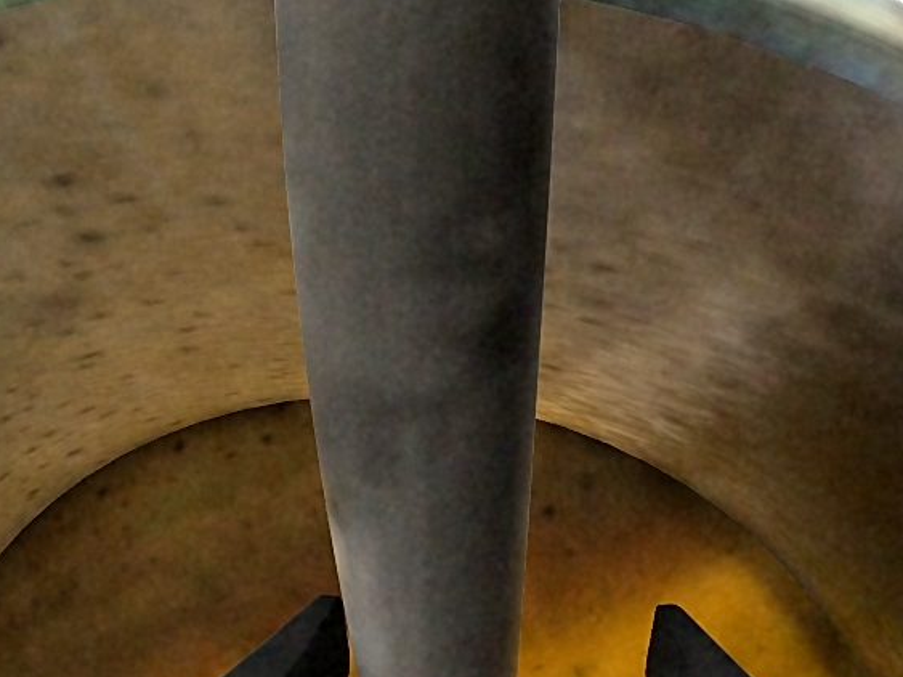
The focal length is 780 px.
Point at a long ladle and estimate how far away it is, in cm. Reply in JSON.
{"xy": [441, 295], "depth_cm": 5.6}
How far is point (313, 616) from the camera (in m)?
0.09
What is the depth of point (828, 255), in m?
0.10
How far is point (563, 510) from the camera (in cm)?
24.4
